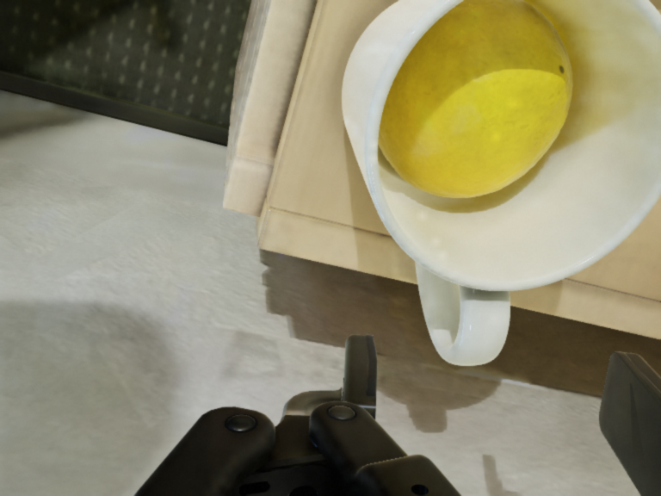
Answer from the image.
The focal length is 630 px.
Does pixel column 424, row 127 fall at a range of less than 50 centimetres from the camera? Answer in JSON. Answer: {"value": true}
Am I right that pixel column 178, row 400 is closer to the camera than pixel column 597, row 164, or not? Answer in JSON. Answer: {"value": false}
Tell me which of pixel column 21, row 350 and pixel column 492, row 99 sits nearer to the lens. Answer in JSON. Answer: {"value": "pixel column 492, row 99"}
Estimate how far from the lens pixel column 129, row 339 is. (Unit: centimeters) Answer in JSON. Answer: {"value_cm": 36.5}
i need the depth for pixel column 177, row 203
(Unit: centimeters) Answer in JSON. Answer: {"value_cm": 60.3}
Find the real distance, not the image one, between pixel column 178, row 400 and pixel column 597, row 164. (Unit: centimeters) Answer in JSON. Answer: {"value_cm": 23.0}
